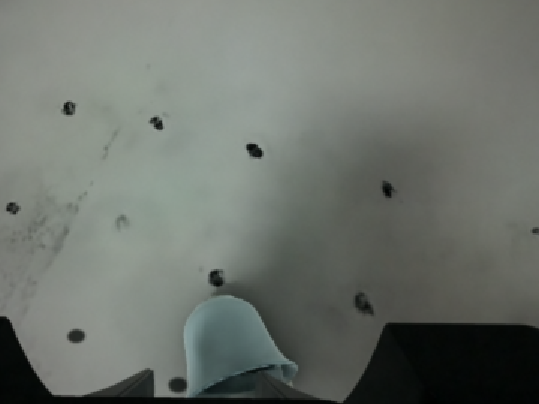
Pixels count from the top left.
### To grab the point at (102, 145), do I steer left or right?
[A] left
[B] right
A

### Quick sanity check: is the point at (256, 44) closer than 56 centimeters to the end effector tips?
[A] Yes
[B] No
A

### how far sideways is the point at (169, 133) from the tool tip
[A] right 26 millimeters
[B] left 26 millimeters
B

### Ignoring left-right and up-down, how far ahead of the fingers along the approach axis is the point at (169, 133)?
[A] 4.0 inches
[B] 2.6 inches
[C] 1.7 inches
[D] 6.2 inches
D

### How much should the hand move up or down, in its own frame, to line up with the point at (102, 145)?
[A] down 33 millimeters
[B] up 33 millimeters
B

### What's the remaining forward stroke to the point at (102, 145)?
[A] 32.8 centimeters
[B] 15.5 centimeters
B

